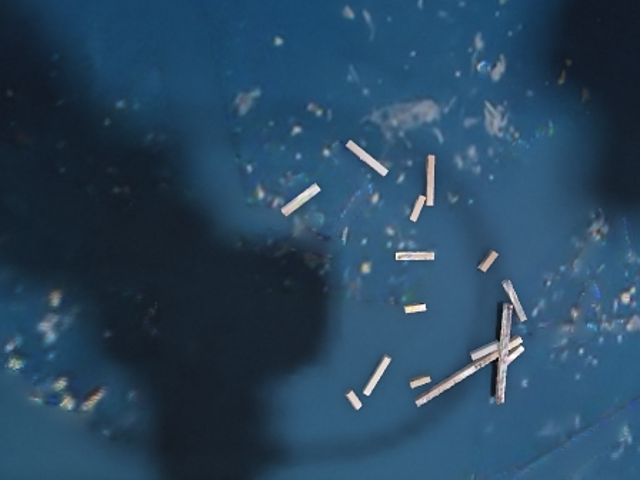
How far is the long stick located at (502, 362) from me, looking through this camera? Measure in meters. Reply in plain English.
The z-distance from the camera to the long stick located at (502, 362) is 0.177 m.

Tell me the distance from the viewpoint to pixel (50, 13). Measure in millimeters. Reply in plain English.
The camera is separated from pixel (50, 13) by 186 mm.

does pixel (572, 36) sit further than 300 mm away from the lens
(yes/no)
No

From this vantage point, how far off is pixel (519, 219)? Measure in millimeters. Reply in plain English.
The camera sees pixel (519, 219) at a depth of 176 mm.

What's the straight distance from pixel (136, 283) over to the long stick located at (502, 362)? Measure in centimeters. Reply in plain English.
The vector from pixel (136, 283) to the long stick located at (502, 362) has a length of 19.7 cm.

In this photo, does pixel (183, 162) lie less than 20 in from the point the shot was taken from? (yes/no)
Yes

